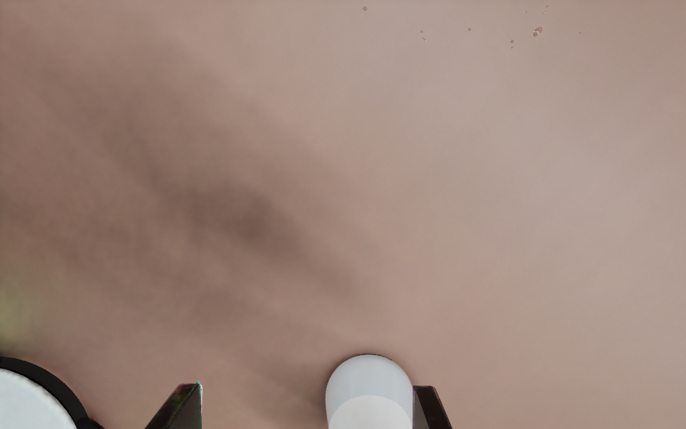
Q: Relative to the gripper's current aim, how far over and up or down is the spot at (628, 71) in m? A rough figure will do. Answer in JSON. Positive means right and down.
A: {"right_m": 0.20, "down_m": -0.15}
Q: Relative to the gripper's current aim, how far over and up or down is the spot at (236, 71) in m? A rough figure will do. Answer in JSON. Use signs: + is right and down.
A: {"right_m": -0.06, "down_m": -0.16}
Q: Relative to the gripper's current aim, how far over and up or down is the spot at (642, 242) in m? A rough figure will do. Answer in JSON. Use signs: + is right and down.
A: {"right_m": 0.23, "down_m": -0.04}
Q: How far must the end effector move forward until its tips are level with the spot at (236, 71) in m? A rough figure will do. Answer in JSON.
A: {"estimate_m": 0.16}
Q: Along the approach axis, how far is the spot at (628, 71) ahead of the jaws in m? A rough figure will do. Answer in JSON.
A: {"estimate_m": 0.15}
